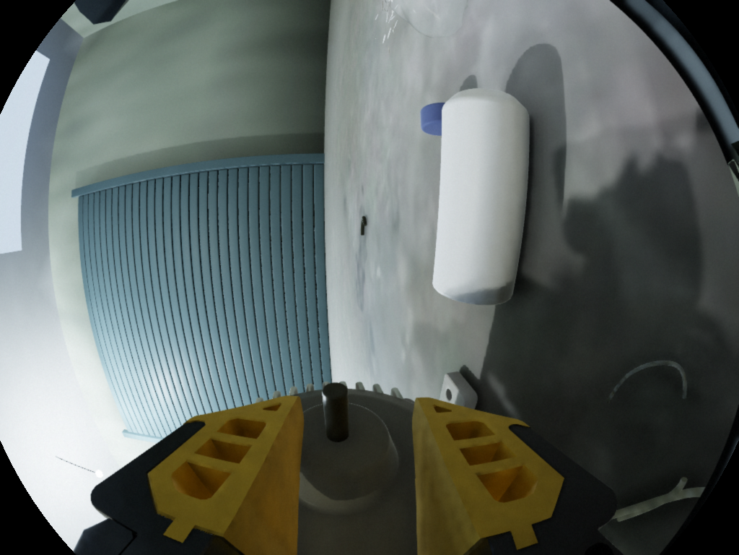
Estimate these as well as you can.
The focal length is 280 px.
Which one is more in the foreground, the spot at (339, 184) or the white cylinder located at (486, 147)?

the white cylinder located at (486, 147)

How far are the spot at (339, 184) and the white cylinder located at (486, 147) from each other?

0.894 m

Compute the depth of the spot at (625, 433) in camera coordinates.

0.060 m

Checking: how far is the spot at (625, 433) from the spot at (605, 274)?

0.062 m

